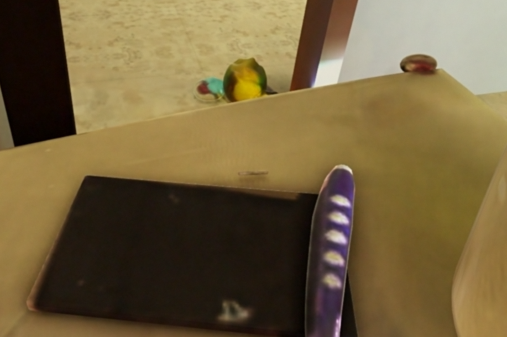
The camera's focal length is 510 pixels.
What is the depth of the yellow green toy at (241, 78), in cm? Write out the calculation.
Actual size ≈ 13.3 cm
Opposite edges: (222, 83), (265, 74)
Size in the image = √((265 − 222)² + (83 − 74)²) = 44 px
Depth = focal length × actual size ÷ size in the image = 510 × 13.3 ÷ 44 = 154.2 cm
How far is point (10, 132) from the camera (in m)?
0.330
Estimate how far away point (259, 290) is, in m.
0.203
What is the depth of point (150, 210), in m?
0.231
